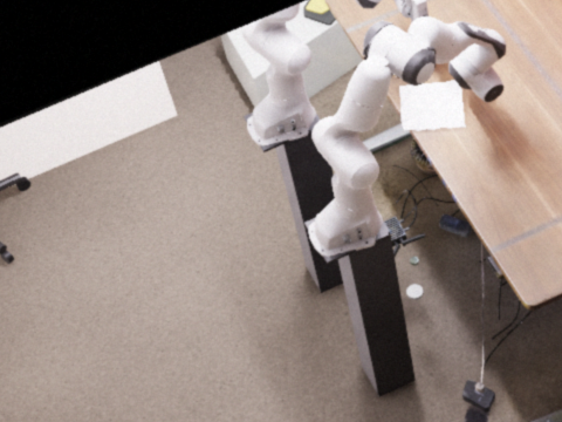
### Guess how far the spot at x=149, y=130 is from the lens.
A. 11.59 m
B. 8.11 m
C. 5.67 m
C

### Say the depth of the white tissue at pixel x=446, y=104.
A. 2.03 m
B. 4.33 m
B

### From this vantage point, how far off is the spot at x=519, y=417?
A. 1.30 m
B. 2.44 m
C. 4.58 m
C

### Determine whether the spot at x=144, y=63 is positioned at a distance of less than 1 m from the camera.
A. Yes
B. No
B

### Give the 3D distance separating the spot at x=144, y=63 and the spot at x=210, y=73.
A. 3.41 m
B. 1.90 m
A

